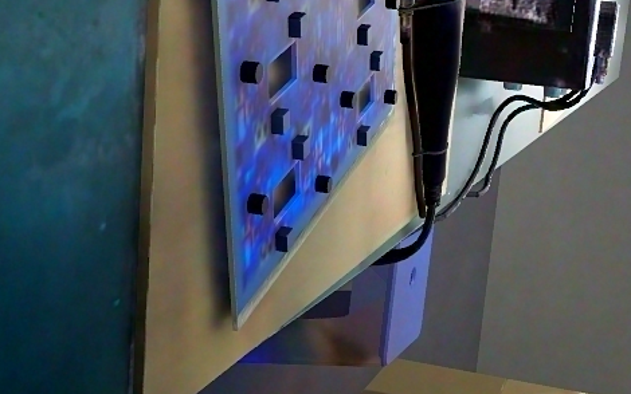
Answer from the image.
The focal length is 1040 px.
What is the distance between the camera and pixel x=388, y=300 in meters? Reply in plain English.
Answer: It's about 1.506 m away.
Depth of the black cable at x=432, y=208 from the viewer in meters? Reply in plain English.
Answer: 0.520 m from the camera.
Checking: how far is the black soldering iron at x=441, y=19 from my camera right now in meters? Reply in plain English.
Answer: 0.447 m.
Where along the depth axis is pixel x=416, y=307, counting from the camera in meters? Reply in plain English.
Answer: The camera is 1.679 m from pixel x=416, y=307.
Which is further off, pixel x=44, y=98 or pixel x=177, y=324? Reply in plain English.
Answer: Pixel x=177, y=324 is the more distant one.
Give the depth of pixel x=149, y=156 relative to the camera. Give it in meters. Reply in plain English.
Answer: Close to 0.248 m.
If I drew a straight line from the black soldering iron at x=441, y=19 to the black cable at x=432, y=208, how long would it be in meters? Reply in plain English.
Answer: Close to 0.111 m.
